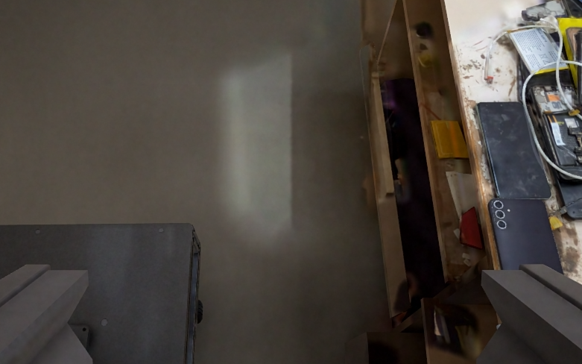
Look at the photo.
| more distant of the point at (57, 78) / the open phone at (568, 147) | the point at (57, 78) |
| distance from the open phone at (568, 147) to the white charging cable at (572, 113) | 5 cm |
| depth at the black phone display panel at (495, 119) | 73 cm |
| farther from viewpoint the white charging cable at (572, 113) vs the point at (288, 252) | the point at (288, 252) |
| measured distance the point at (53, 250) to the black phone display panel at (495, 119) | 81 cm |
| camera-nearest of the point at (366, 146) and the point at (53, 250) | the point at (53, 250) |
